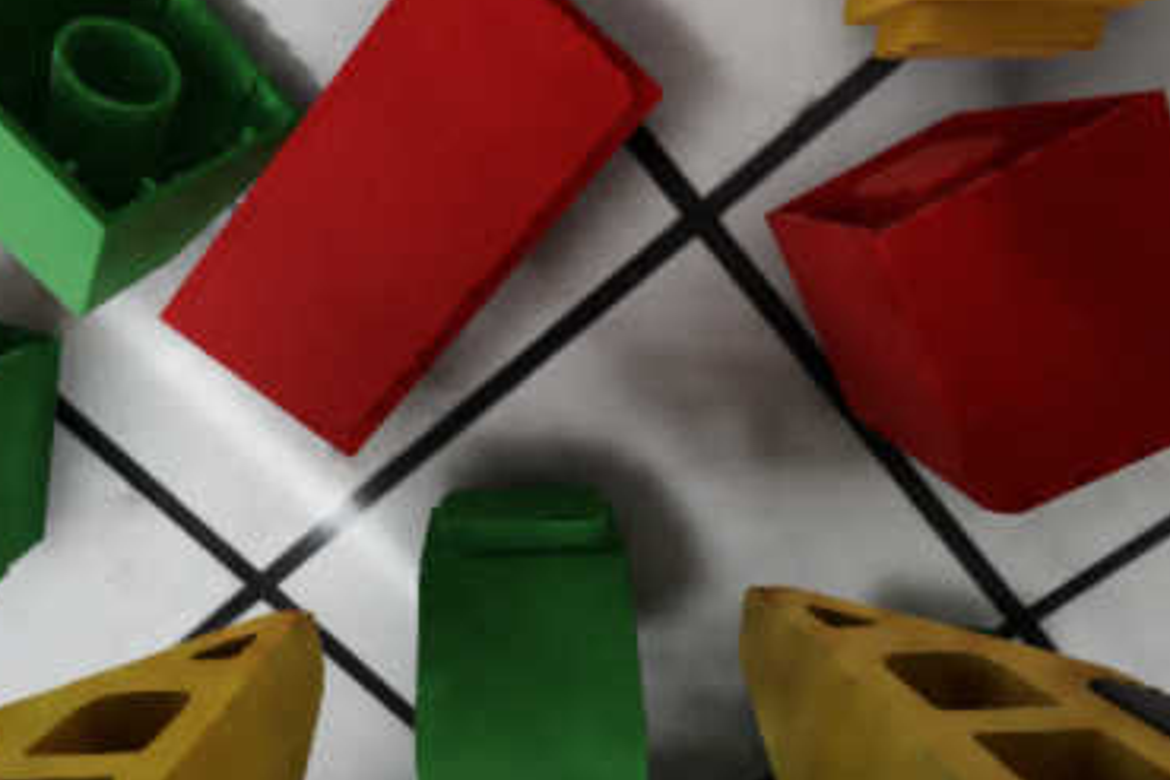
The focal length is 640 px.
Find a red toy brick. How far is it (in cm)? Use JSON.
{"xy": [429, 122], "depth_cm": 7.3}
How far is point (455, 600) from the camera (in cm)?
9.4
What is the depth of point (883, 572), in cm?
11.6
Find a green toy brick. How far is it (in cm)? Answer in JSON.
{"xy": [499, 699], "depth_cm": 8.9}
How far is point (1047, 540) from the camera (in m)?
0.115
